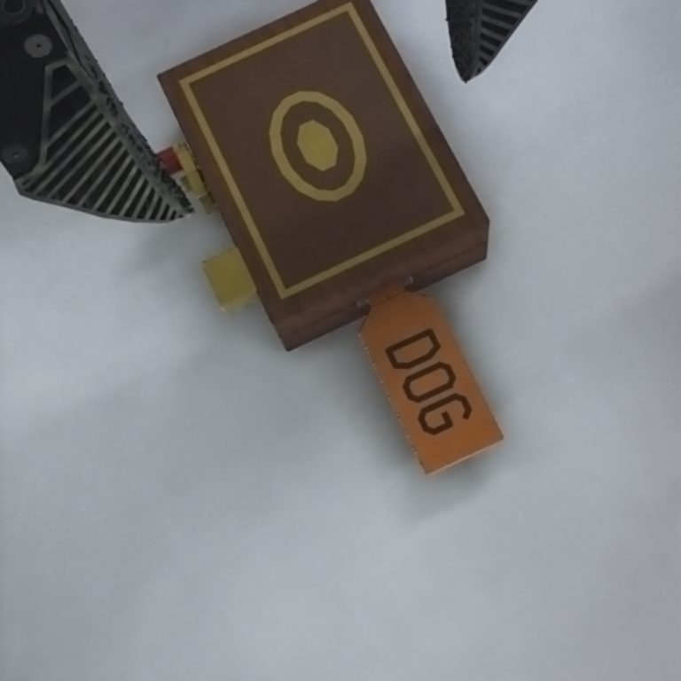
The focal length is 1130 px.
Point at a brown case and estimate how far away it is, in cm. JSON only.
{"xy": [339, 144], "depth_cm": 29.8}
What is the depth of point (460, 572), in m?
0.294
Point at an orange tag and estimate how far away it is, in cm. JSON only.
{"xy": [436, 418], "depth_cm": 29.0}
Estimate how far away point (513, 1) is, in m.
0.256
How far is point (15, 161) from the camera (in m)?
0.232
